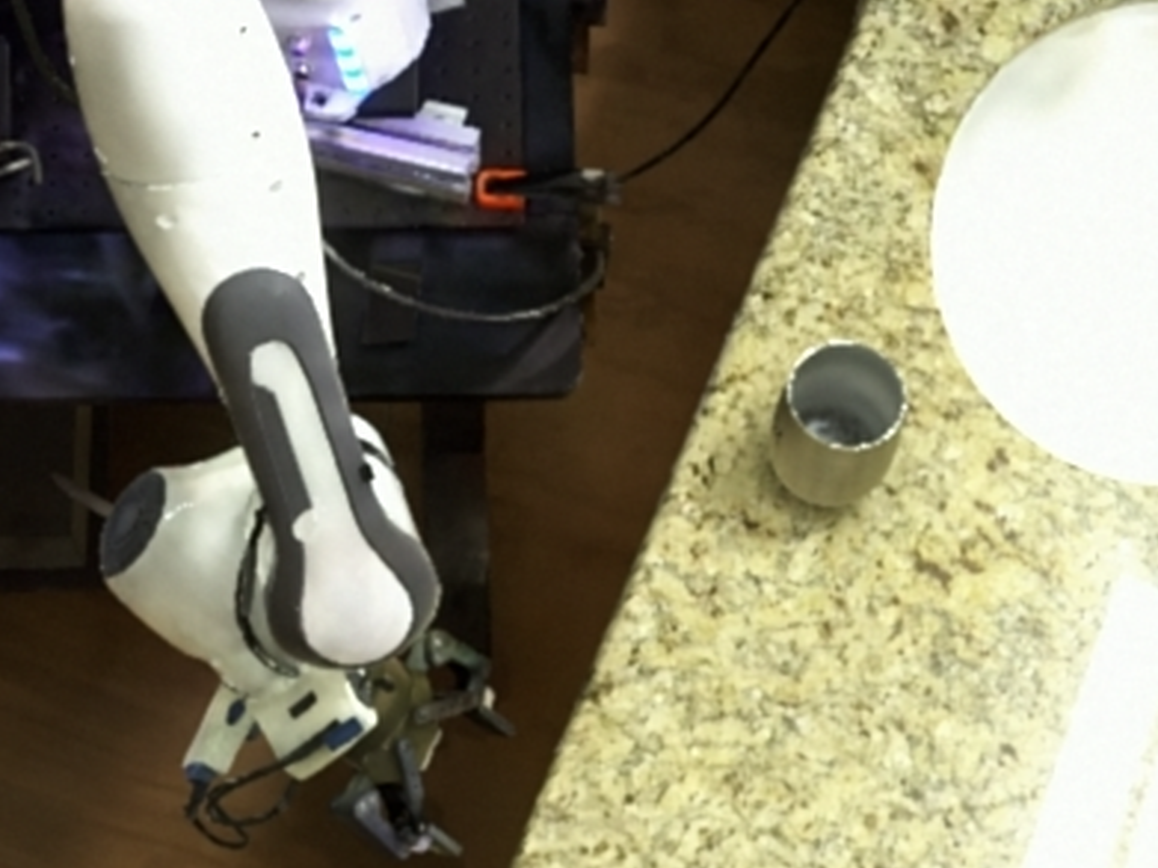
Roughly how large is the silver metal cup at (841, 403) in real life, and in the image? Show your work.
True span ≈ 11.1 cm
Edges: (817, 503), (857, 343)
Span in pixels = √((857 - 817)² + (503 - 343)²) = 165 px
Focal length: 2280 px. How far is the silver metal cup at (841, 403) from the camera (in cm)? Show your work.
Distance = focal length · true span / span in pixels = 2280 · 11.1 / 165 = 153.4 cm
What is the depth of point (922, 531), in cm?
157.7
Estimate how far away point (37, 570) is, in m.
2.375
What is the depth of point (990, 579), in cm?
156.6
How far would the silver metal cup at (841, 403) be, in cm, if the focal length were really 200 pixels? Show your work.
Distance = focal length · true span / span in pixels = 200 · 11.1 / 165 = 13.5 cm
